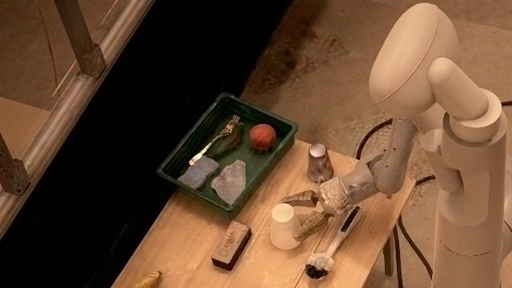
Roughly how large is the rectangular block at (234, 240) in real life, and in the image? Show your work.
Actual size ~ 13.2 cm
Opposite edges: (219, 267), (244, 224)
Size in pixels = sqrt((244 - 219)**2 + (267 - 224)**2) = 50 px
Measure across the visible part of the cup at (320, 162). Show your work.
Actual size ~ 6.6 cm
Opposite edges: (308, 166), (330, 159)
Size in pixels = sqrt((330 - 308)**2 + (166 - 159)**2) = 23 px
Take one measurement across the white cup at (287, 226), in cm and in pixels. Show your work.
Actual size ~ 7.5 cm
Opposite edges: (271, 226), (300, 226)
Size in pixels = 300 - 271 = 29 px
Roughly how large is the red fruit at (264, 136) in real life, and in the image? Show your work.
Actual size ~ 7.4 cm
Opposite edges: (249, 136), (276, 136)
Size in pixels = 276 - 249 = 27 px
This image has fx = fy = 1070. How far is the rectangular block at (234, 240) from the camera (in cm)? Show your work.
Distance = focal length * actual size / size in pixels = 1070 * 13.2 / 50 = 282.5 cm
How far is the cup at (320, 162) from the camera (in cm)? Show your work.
Distance = focal length * actual size / size in pixels = 1070 * 6.6 / 23 = 307.0 cm
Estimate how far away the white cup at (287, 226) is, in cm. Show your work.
Distance = focal length * actual size / size in pixels = 1070 * 7.5 / 29 = 276.7 cm
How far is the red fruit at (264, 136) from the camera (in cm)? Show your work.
Distance = focal length * actual size / size in pixels = 1070 * 7.4 / 27 = 293.3 cm
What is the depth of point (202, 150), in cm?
301.6
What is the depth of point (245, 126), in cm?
307.5
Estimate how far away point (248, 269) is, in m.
2.787
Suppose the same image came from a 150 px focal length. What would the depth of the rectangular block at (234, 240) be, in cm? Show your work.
Distance = focal length * actual size / size in pixels = 150 * 13.2 / 50 = 39.6 cm
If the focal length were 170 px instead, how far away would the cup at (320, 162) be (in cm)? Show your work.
Distance = focal length * actual size / size in pixels = 170 * 6.6 / 23 = 48.8 cm
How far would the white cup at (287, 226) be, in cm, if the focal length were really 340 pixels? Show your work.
Distance = focal length * actual size / size in pixels = 340 * 7.5 / 29 = 87.9 cm
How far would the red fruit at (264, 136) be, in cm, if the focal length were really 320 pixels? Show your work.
Distance = focal length * actual size / size in pixels = 320 * 7.4 / 27 = 87.7 cm
